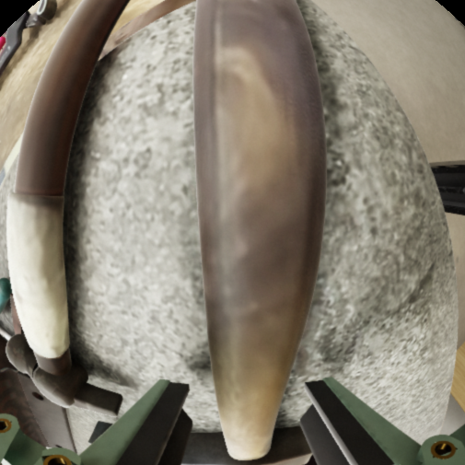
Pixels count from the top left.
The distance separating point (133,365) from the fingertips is 0.054 m.
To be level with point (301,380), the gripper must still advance 0.015 m.
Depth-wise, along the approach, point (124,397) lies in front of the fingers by 0.023 m.
